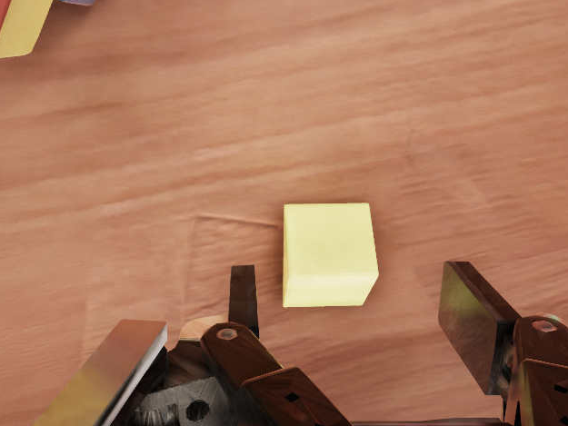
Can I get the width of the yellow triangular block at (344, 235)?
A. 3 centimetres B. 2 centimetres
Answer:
A
